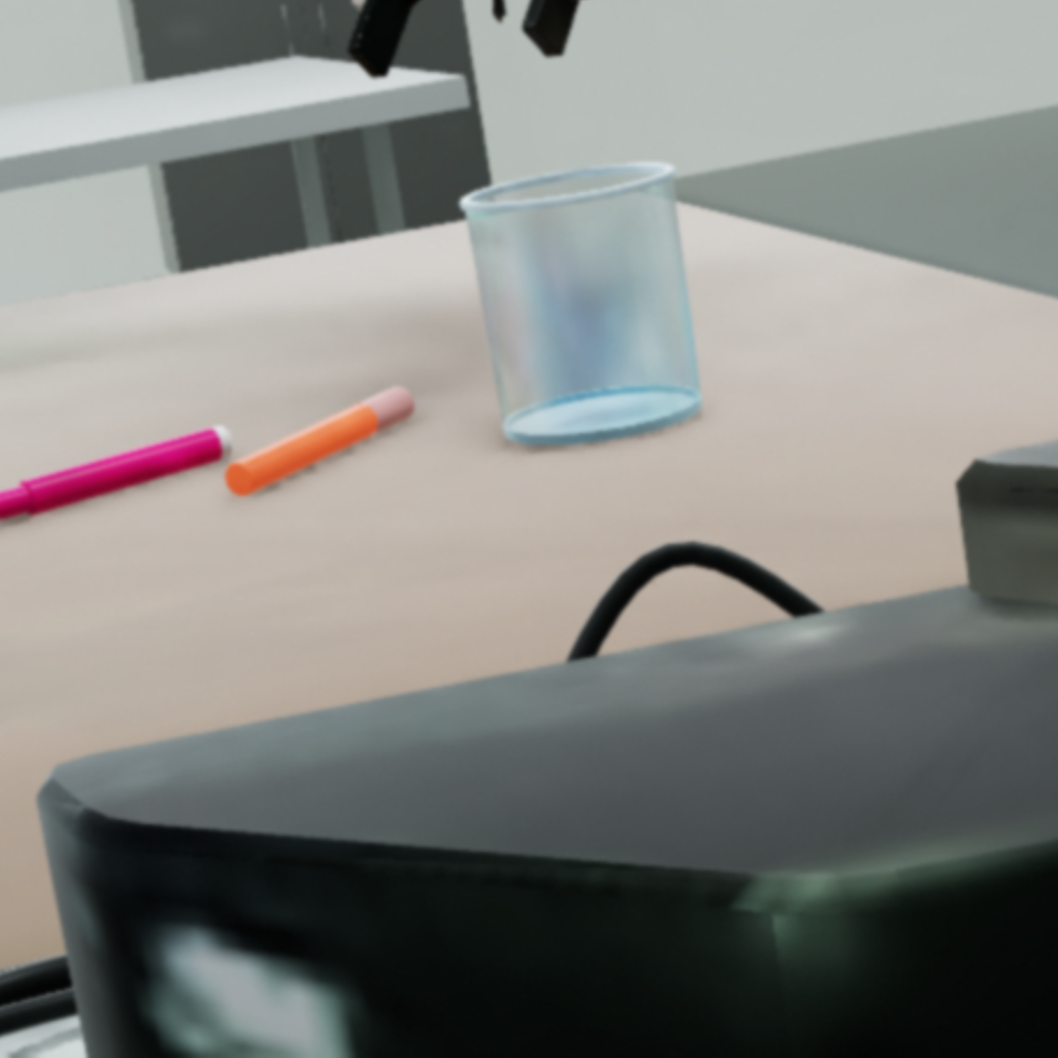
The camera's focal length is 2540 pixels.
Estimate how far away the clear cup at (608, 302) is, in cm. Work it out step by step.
True size ≈ 8.2 cm
Opposite edges: (483, 320), (687, 291)
Size in pixels = √((687 - 483)² + (320 - 291)²) = 206 px
Depth = focal length × true size / size in pixels = 2540 × 8.2 / 206 = 101.1 cm
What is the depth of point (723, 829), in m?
0.36
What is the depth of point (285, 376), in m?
1.26
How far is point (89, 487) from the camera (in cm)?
104.4
